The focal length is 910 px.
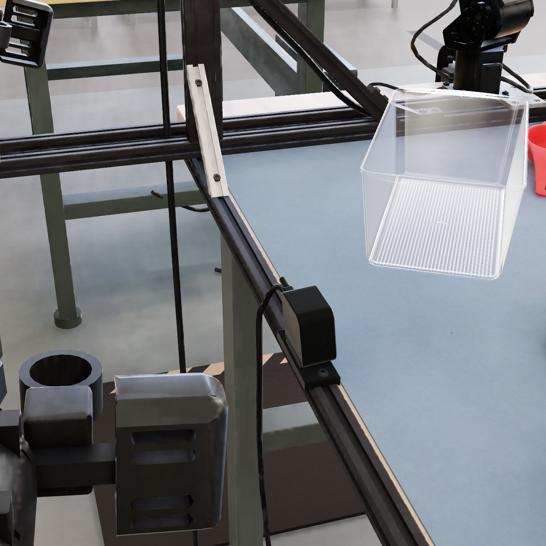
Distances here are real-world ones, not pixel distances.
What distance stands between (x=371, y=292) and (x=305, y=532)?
3.316 feet

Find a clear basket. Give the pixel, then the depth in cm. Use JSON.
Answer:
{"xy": [418, 182], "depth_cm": 75.4}

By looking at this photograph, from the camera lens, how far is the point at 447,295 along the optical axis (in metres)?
0.790

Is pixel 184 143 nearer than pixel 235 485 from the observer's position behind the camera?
Yes

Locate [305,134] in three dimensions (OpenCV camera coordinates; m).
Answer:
(0.038, -0.165, 1.078)

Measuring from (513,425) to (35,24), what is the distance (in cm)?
54.4

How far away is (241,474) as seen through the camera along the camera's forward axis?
1433mm

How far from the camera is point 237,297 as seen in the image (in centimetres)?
127.0

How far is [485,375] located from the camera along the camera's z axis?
688 millimetres

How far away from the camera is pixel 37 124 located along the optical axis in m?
2.005

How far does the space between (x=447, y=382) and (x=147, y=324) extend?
1685 mm

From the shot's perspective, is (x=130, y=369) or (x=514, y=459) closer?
(x=514, y=459)

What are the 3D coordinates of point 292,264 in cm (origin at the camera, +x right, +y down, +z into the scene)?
(1.8, -0.8, 83.7)

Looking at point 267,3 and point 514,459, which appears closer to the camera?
point 514,459

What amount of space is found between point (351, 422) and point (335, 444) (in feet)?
0.061

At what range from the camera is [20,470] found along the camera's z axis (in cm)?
29.0

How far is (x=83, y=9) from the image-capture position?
192.1cm

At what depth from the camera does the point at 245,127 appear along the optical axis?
3.665ft
